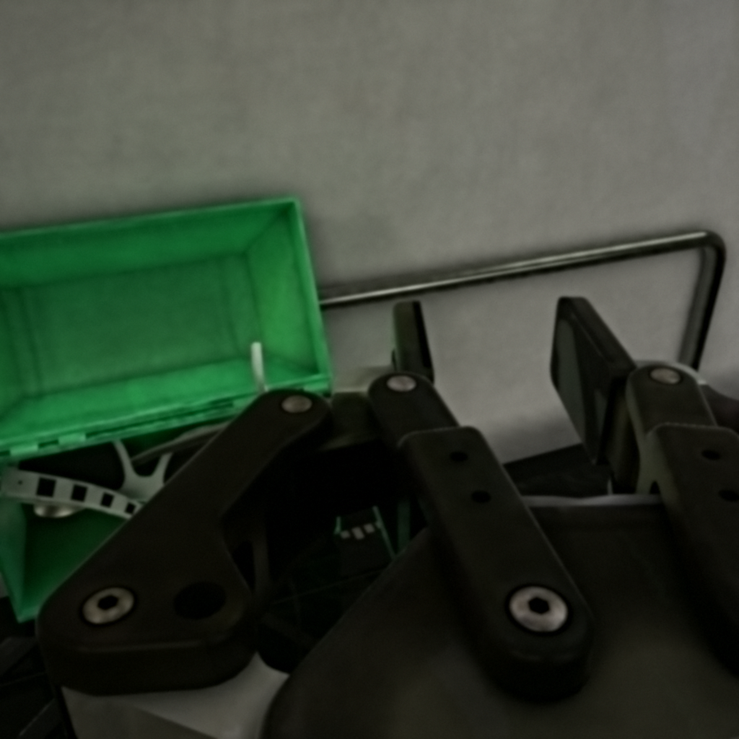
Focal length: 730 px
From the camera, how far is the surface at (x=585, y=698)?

Maybe 73 millimetres.

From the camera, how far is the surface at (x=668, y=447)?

Maybe 101 millimetres.

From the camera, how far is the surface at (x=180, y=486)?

Maybe 101 millimetres.

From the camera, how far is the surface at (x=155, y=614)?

Maybe 81 millimetres.

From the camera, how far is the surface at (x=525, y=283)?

Maybe 390 millimetres.

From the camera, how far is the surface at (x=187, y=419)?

Maybe 277 millimetres.

